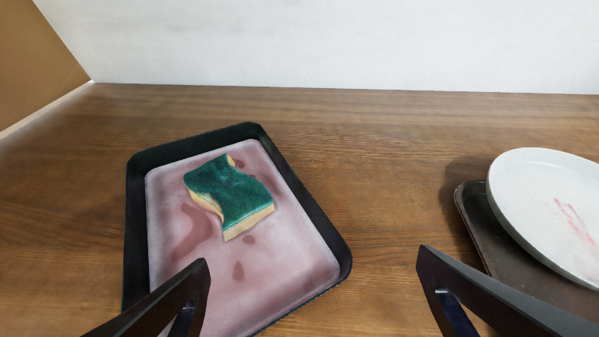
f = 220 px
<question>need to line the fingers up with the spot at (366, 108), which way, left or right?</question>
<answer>Right.</answer>
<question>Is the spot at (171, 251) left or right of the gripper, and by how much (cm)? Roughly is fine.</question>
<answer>Left: 14 cm.</answer>
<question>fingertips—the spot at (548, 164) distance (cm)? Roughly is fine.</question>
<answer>40 cm.</answer>
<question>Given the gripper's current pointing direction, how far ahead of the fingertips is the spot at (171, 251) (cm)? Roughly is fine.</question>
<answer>11 cm.</answer>
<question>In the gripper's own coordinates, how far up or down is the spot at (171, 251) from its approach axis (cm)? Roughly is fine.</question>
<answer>Down: 9 cm.</answer>
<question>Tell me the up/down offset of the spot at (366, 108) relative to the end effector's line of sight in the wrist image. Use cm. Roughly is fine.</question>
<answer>Up: 2 cm.</answer>
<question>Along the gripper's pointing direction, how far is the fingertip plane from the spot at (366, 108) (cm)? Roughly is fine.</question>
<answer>40 cm.</answer>
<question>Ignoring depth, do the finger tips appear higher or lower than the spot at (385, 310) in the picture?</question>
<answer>Higher.</answer>
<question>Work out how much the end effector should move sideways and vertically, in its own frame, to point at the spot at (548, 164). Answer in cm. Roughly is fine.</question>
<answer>Right: 35 cm, then down: 3 cm.</answer>
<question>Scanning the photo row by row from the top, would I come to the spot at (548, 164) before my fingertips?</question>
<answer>Yes.</answer>
